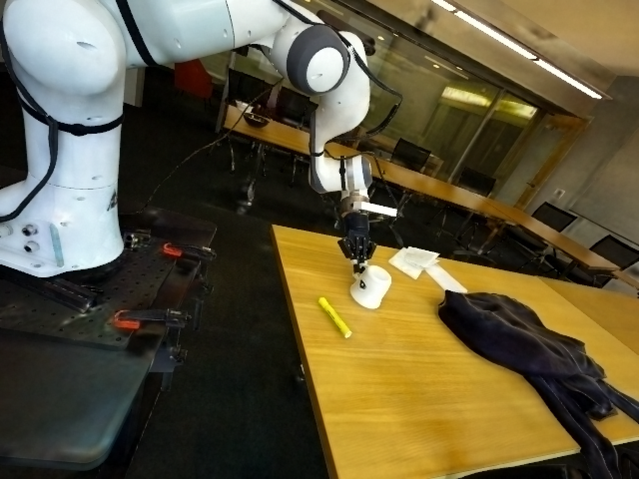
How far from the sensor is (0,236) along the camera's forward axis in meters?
0.440

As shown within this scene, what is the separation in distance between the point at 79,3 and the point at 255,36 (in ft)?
0.723

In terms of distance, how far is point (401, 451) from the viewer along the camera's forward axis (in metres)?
0.509

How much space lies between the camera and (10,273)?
0.468 m

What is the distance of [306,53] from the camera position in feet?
1.506

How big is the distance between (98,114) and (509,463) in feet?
2.953

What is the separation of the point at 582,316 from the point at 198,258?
1653 millimetres

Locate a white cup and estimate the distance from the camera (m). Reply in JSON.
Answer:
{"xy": [365, 291], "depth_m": 0.806}

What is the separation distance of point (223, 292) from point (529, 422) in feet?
4.803

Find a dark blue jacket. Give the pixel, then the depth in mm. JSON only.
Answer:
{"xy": [479, 322], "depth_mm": 858}

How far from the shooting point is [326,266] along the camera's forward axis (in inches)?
36.51

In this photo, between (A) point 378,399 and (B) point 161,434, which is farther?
(B) point 161,434

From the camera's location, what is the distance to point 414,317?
0.867m

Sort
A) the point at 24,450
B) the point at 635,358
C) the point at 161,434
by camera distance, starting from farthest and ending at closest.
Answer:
the point at 635,358, the point at 161,434, the point at 24,450

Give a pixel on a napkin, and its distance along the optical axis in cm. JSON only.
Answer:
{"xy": [411, 254], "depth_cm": 118.8}

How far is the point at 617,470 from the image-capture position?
66.9 centimetres

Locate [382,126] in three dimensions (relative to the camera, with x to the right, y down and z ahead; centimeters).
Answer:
(15.4, -27.5, 73.2)

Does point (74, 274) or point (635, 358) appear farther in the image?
point (635, 358)

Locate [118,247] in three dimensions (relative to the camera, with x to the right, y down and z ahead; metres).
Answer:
(-0.369, 0.016, 0.553)

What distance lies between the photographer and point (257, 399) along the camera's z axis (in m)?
1.266
